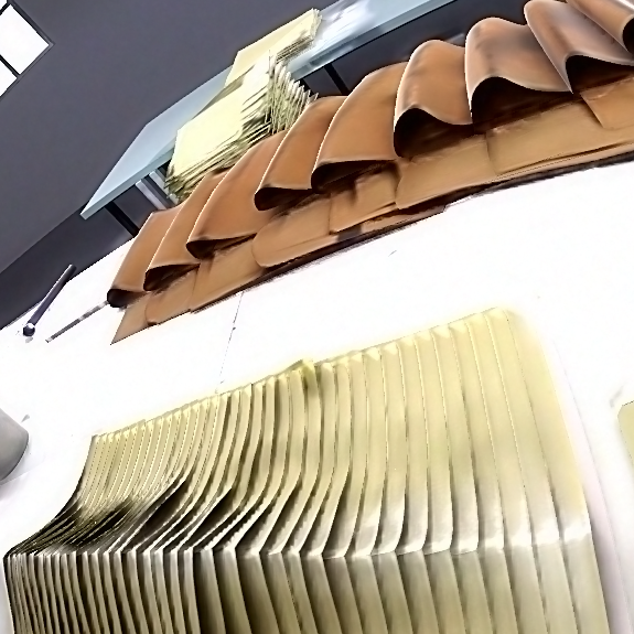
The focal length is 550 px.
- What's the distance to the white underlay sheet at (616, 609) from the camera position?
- Around 277mm.
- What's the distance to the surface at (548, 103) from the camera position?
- Around 691mm.
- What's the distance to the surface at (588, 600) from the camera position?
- Around 283mm.
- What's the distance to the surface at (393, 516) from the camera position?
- Around 398mm.
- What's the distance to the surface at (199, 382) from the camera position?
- Around 716mm.
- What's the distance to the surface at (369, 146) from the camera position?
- Around 815mm.
